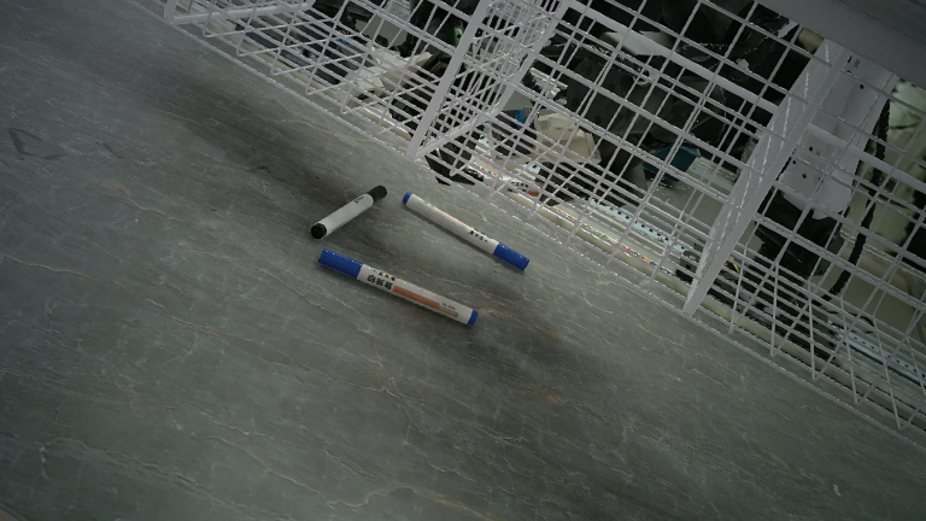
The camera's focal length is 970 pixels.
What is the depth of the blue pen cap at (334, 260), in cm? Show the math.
Actual size ≈ 3.4 cm
Edges: (320, 255), (360, 271)
Size in pixels = sqrt((360 - 320)^2 + (271 - 255)^2) = 43 px
Distance = focal length * actual size / size in pixels = 970 * 3.4 / 43 = 76.7 cm
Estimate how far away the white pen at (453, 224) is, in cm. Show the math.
Actual size ≈ 10.3 cm
Edges: (404, 196), (495, 248)
Size in pixels = sqrt((495 - 404)^2 + (248 - 196)^2) = 105 px
Distance = focal length * actual size / size in pixels = 970 * 10.3 / 105 = 95.2 cm
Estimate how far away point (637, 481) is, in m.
0.71
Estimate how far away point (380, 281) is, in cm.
78.9
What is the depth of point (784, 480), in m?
0.81
